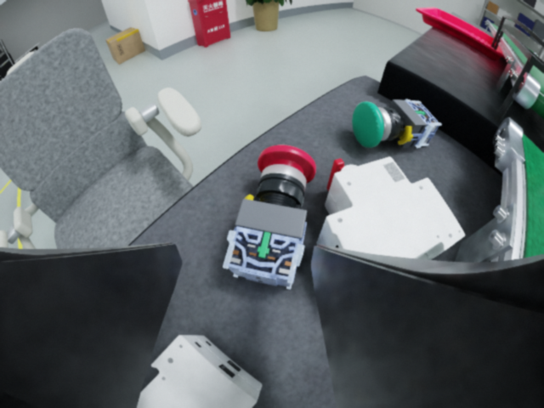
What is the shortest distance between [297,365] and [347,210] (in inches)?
3.57

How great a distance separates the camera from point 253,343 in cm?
11.8

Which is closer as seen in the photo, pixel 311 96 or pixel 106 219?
pixel 106 219

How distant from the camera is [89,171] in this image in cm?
51.1

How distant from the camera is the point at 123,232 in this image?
1.501ft

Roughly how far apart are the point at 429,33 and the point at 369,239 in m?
0.48

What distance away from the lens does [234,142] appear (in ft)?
4.06

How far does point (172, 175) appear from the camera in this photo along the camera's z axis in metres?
0.54

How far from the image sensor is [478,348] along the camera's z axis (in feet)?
0.04

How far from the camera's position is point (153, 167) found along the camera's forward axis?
1.808 ft

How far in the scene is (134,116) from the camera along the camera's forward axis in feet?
1.32

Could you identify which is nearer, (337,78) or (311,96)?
(311,96)

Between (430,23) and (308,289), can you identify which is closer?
(308,289)

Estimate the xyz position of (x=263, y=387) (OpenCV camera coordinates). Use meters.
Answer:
(-0.005, 0.102, 0.104)

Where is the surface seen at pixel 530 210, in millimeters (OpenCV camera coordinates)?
(157, 4, 81)

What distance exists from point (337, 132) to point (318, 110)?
34 mm

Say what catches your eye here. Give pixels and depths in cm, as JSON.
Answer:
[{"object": "red button switch", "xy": [269, 221], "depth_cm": 12.3}, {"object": "red tray", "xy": [470, 37], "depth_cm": 29.2}]

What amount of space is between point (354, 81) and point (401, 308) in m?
0.29
